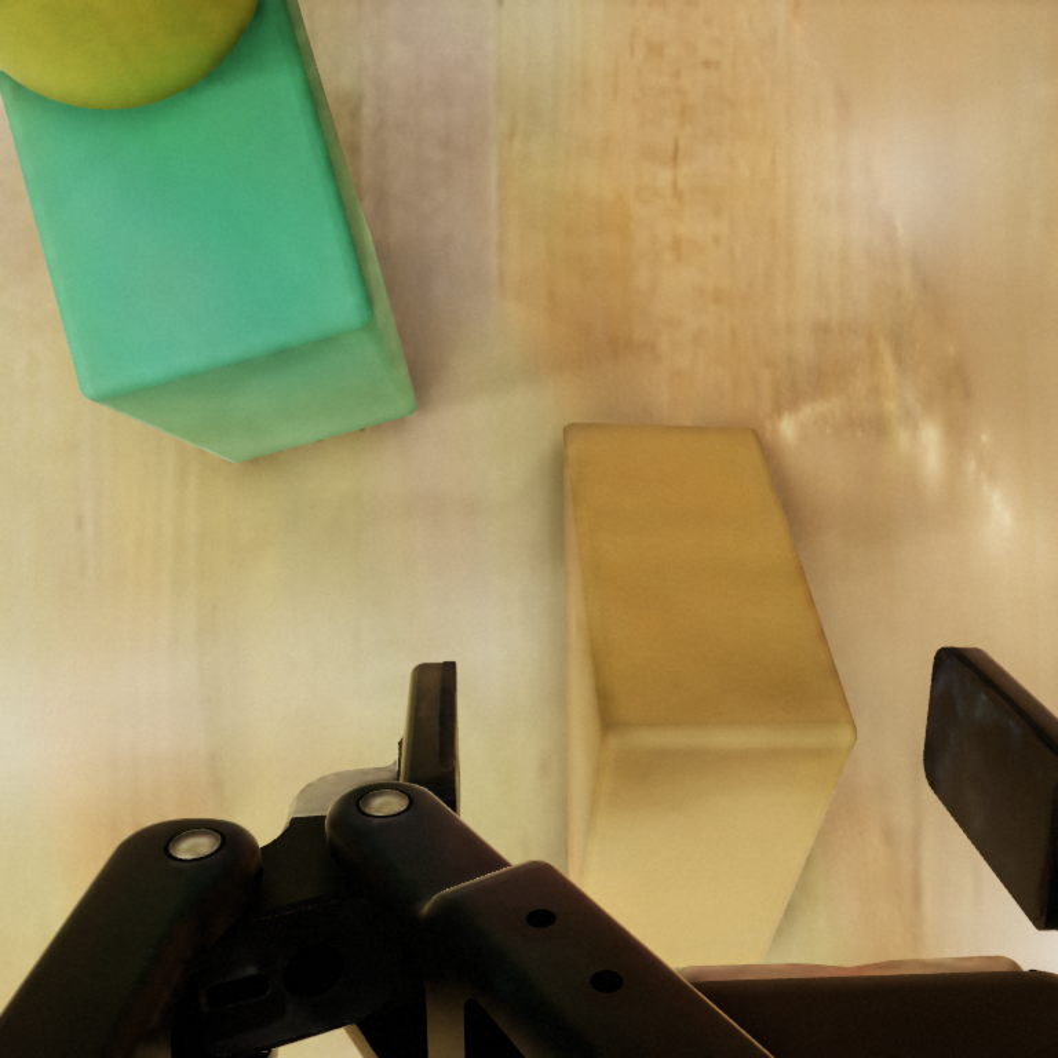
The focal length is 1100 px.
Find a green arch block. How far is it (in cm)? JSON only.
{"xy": [204, 251], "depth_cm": 13.5}
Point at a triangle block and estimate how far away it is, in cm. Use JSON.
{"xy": [670, 540], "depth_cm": 18.6}
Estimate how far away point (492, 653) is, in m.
0.21
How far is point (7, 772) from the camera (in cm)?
20.4
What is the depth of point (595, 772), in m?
0.17
